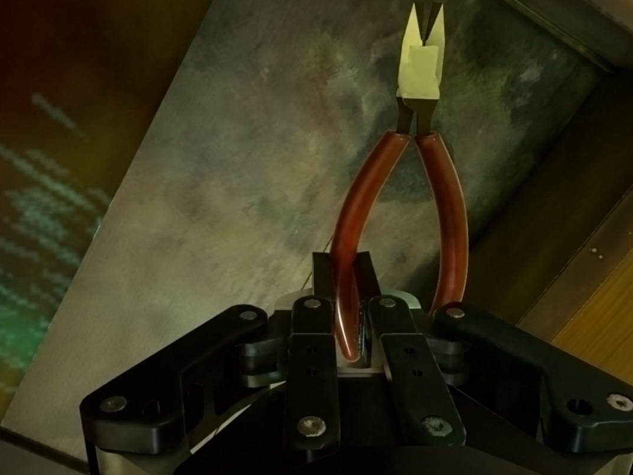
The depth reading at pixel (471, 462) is 9 centimeters.
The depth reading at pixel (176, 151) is 34 centimeters.
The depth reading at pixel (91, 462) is 14 centimeters.
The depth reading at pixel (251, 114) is 33 centimeters.
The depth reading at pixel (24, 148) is 18 centimeters.
